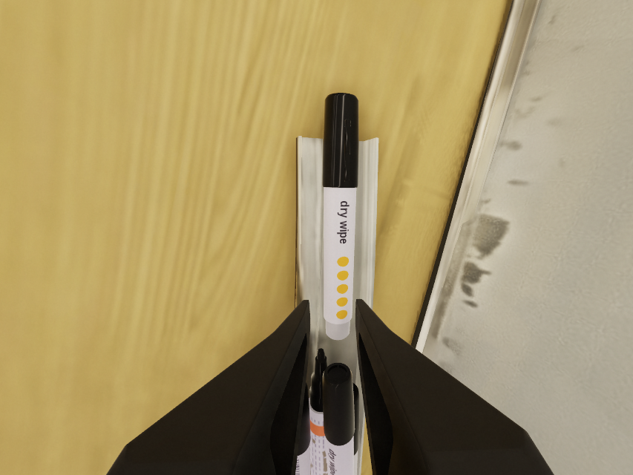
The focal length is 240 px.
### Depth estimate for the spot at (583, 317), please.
0.086 meters

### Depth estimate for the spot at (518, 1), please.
0.120 meters

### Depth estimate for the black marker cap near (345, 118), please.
0.105 meters

